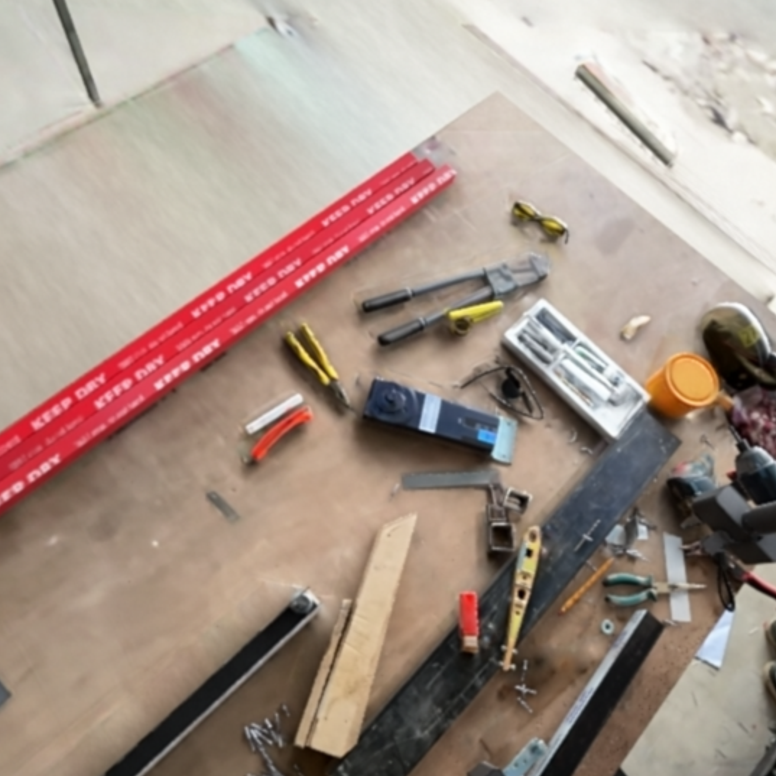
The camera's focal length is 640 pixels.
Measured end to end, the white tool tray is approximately 33.3 cm.
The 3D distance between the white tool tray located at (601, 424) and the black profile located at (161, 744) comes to 104.4 cm.
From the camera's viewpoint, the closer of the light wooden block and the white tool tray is the light wooden block.
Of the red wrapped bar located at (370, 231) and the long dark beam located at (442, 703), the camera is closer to the long dark beam.
